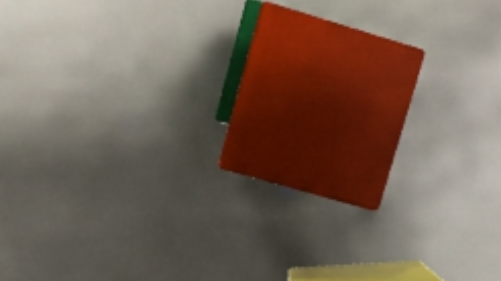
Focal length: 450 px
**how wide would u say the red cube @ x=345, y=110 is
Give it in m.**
0.049 meters

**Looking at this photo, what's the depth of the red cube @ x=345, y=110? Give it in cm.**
13.0 centimeters

